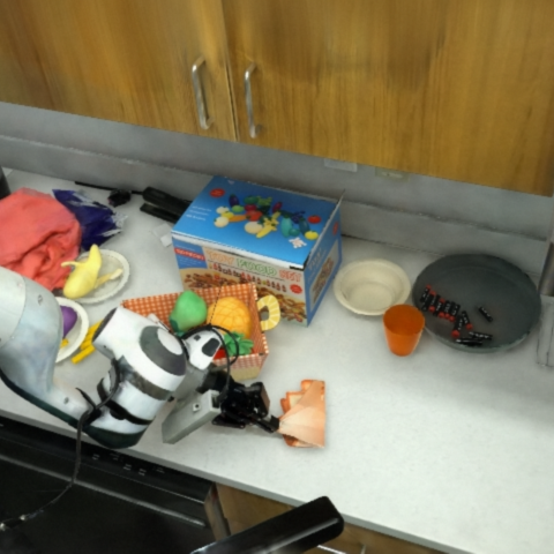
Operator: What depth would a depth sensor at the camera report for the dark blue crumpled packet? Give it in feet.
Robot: About 5.7ft.
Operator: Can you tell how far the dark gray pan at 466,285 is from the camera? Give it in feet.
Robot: About 5.2ft.
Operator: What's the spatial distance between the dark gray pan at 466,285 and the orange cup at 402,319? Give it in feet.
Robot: About 0.6ft.
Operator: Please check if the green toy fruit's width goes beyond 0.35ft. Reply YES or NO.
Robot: NO.
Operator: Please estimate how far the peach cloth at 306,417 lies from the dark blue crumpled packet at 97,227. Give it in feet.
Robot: About 2.3ft.
